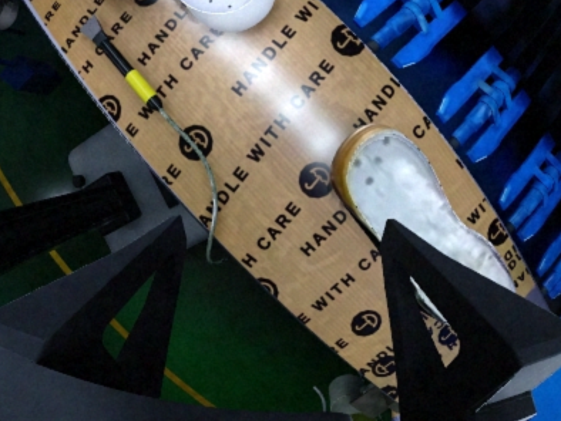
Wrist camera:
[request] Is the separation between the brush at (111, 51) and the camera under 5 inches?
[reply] No.
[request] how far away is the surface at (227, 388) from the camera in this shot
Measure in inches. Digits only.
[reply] 51.8
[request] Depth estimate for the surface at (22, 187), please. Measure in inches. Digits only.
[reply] 45.1
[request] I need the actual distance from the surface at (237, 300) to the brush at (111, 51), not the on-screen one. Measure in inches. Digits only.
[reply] 42.5
